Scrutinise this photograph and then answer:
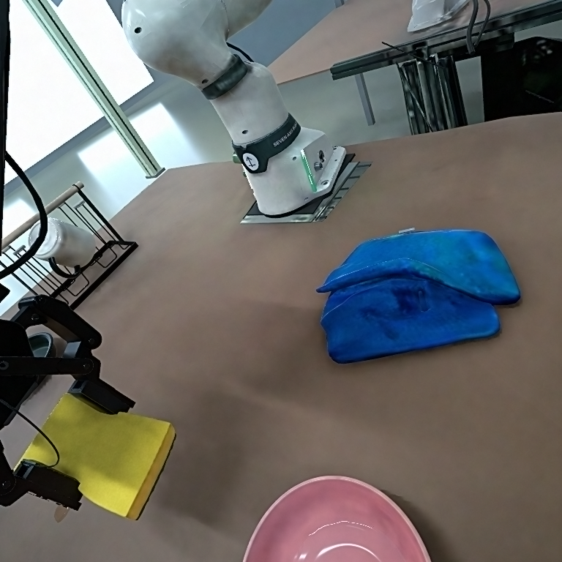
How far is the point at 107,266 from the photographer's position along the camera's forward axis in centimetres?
88.0

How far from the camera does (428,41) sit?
1.078 m

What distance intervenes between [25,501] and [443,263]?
0.595m

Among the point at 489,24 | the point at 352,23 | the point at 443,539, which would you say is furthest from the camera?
the point at 352,23

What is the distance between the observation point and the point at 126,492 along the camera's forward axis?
0.893 ft

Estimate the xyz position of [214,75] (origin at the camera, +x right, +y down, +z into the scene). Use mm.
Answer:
(-98, -305, 556)

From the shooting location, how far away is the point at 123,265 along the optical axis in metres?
0.867

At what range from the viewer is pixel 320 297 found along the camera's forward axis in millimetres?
523

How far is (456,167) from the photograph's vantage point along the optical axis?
23.92 inches

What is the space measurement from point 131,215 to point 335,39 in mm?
1212

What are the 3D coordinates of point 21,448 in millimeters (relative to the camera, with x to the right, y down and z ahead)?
(-384, 248, 555)

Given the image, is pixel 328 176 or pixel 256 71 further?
pixel 328 176

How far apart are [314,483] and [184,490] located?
0.578 feet

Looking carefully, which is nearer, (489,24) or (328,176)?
(328,176)

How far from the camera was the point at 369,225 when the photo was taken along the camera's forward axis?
592mm

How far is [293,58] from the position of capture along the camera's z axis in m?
1.692

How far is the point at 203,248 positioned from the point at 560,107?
118.2 centimetres
